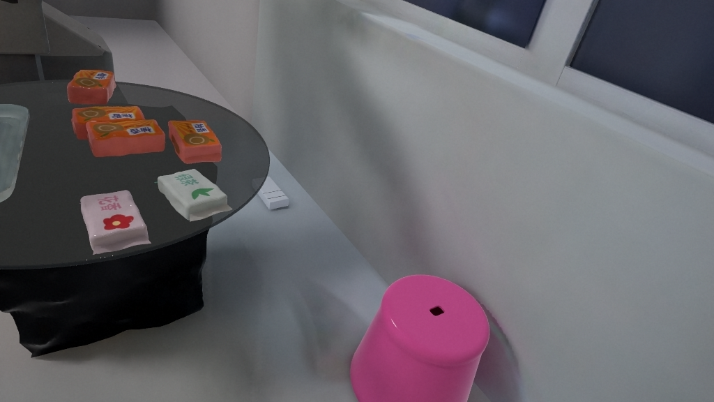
| the white power strip seen at x=272, y=190 compared to the white green soap packet seen at x=201, y=198, nearer | the white green soap packet |
| the pink plastic stool seen at x=425, y=356 range from camera | 75.8 centimeters |
| the point at x=252, y=28 depth value | 165.7 centimeters |
| Euclidean the pink plastic stool seen at x=425, y=356–the orange pink soap packet seen at x=101, y=112 | 70.8 centimeters |
| the orange pink soap packet seen at x=101, y=112 observed depth | 75.8 centimeters |
| the point at x=208, y=156/the point at x=67, y=345 farther from lens | the point at x=67, y=345 |
